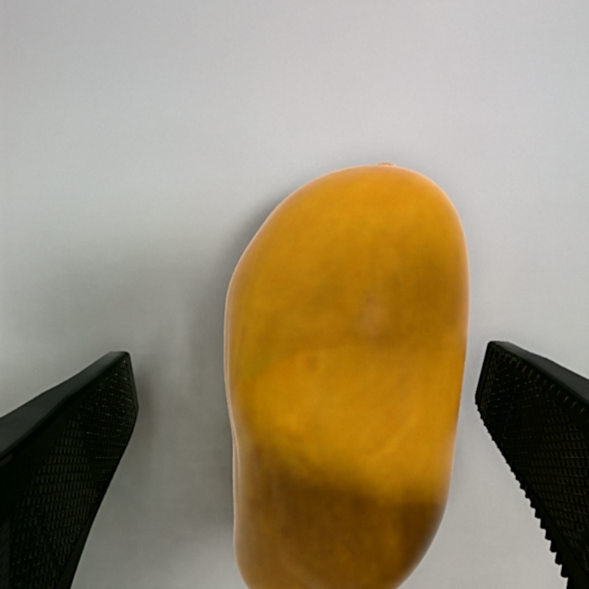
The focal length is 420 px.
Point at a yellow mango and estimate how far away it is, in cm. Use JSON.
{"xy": [373, 441], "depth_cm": 8.2}
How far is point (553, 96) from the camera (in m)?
0.124
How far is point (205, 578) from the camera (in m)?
0.155
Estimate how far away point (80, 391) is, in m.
0.092
